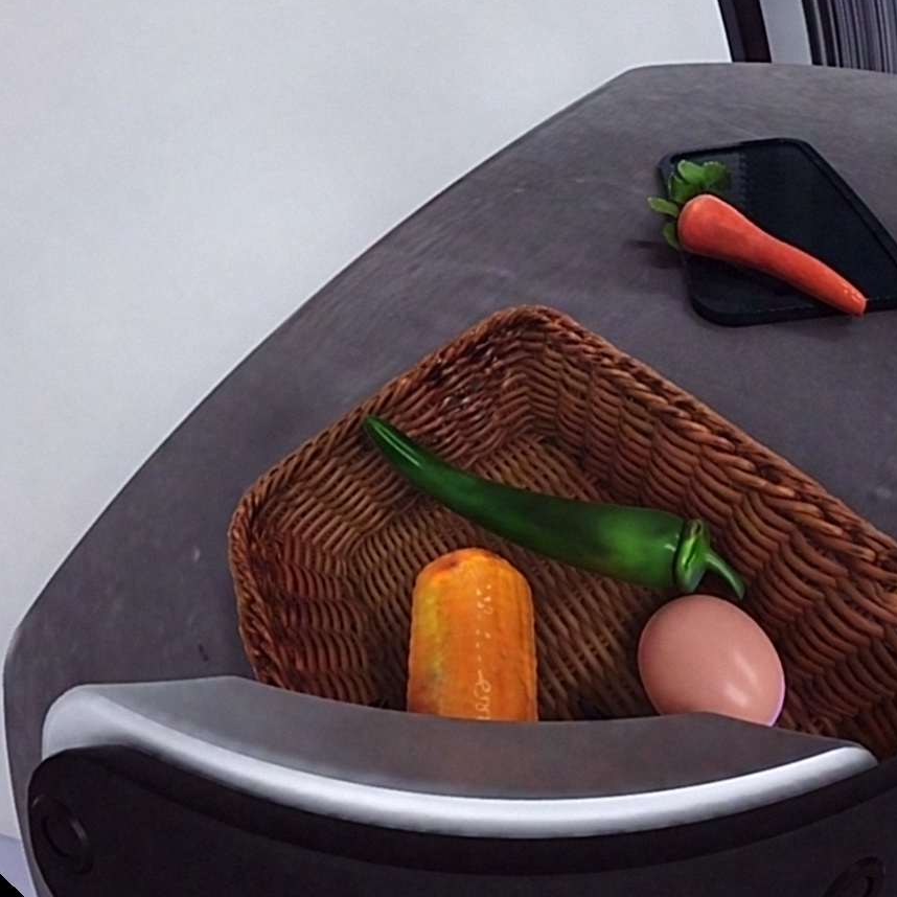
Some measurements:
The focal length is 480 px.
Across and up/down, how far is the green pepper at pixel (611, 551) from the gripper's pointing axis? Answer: right: 0.045 meters and up: 0.054 meters
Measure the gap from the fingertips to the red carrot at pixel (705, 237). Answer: ~0.280 meters
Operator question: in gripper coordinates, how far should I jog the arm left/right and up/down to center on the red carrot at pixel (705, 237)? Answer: right: 0.140 meters and up: 0.206 meters
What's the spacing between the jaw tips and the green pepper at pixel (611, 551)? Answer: ~0.072 meters
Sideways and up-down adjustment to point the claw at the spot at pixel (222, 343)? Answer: left: 0.277 meters and up: 0.161 meters
